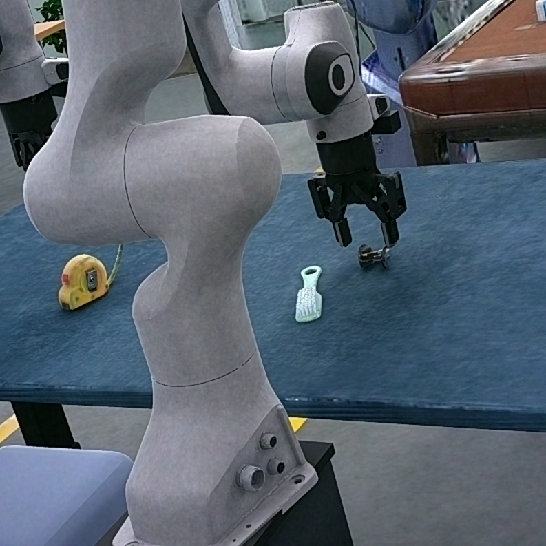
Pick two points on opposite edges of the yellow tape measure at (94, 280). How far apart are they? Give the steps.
True span ≈ 6.8 cm
Endpoints: (82, 254), (102, 295)
Apparent span = √((102 − 82)² + (295 − 254)²) = 46 px
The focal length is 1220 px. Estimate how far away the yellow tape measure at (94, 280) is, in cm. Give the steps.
Distance = focal length × true span ÷ apparent span = 1220 × 6.8 ÷ 46 = 180.3 cm
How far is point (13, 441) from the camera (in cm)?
313.5
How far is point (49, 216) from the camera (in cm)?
114.8
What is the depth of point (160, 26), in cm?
111.7
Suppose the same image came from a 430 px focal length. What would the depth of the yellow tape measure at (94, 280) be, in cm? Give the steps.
Distance = focal length × true span ÷ apparent span = 430 × 6.8 ÷ 46 = 63.6 cm
